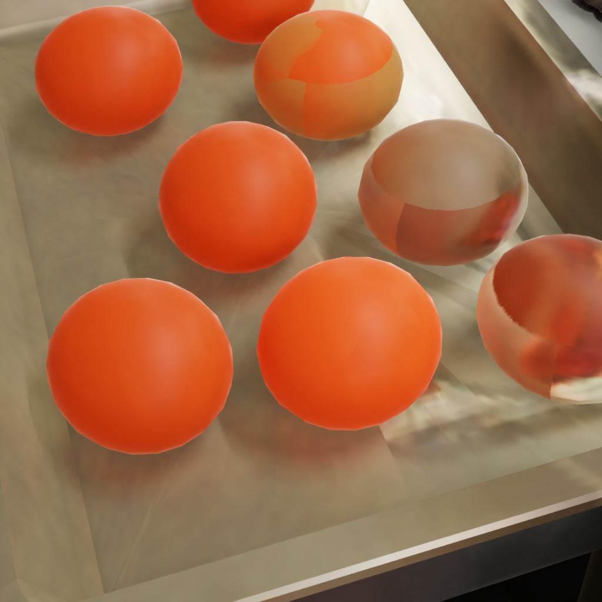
- Estimate depth: the orange sphere located at (332,363). Tell me briefly.
- Close to 360 millimeters.
- Can you tell me whether point (250,95) or point (255,281) is closer to the camera? Answer in a sentence.
- Point (255,281) is in front.
- What's the spatial distance between the orange sphere located at (332,363) and point (133,478)? Answer in a sentence.
- I'd say 82 millimeters.
- Tell which is farther away: point (117,274) or point (292,393). Answer in a sentence.
- That would be point (117,274).
- In terms of distance from the camera, does point (133,478) exceed point (310,265)? (Y/N)
- N.
- For this image, determine the depth of point (554,231). Tell me briefly.
- Looks like 460 millimeters.
- what's the real distance point (554,231) to point (117,274)
Tell me briefly.
- 177 millimeters
